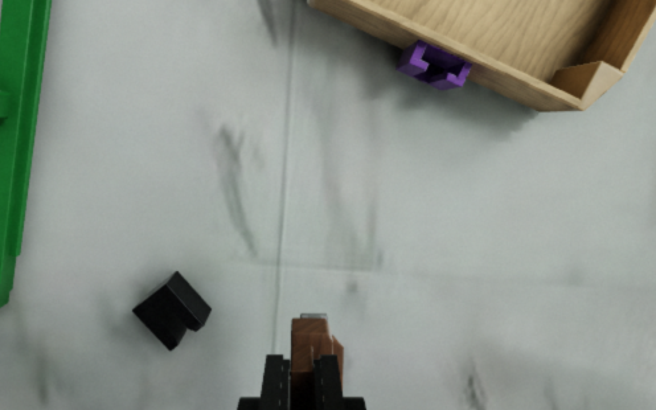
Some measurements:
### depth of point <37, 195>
about 222 mm

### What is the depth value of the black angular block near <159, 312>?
about 217 mm

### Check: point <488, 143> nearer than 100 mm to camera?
no

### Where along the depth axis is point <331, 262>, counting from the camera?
about 238 mm

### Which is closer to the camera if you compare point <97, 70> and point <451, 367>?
point <97, 70>

